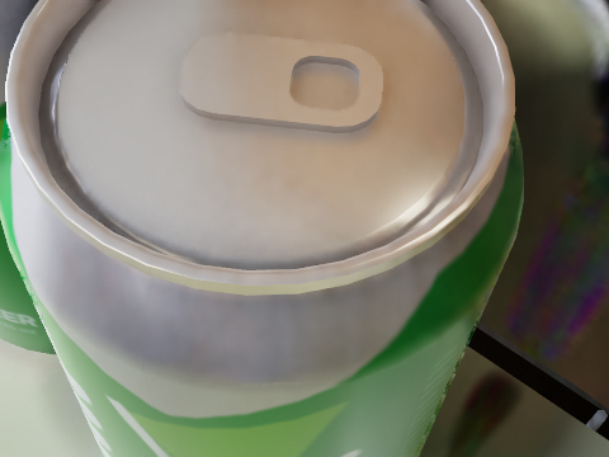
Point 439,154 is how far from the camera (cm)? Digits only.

9.2

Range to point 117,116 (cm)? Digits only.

9.3

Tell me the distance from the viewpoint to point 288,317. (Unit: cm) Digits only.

8.4

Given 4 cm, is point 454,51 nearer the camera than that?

no

